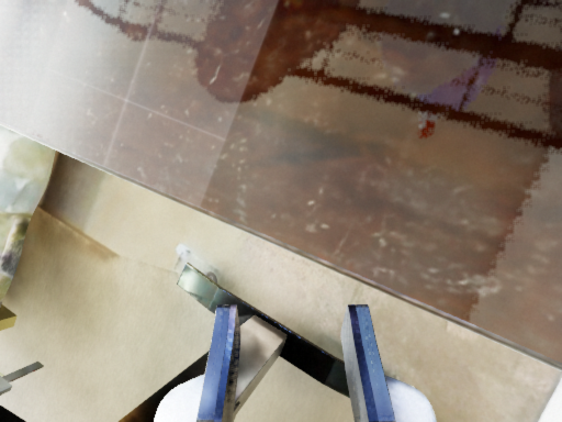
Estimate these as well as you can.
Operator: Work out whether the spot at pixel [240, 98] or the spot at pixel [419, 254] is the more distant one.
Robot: That's the spot at pixel [240, 98].
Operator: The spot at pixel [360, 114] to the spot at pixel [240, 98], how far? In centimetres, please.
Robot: Just about 5.6 cm.
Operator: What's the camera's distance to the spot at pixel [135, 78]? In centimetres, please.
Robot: 17.3 cm.
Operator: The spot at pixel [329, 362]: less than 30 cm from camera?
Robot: No.
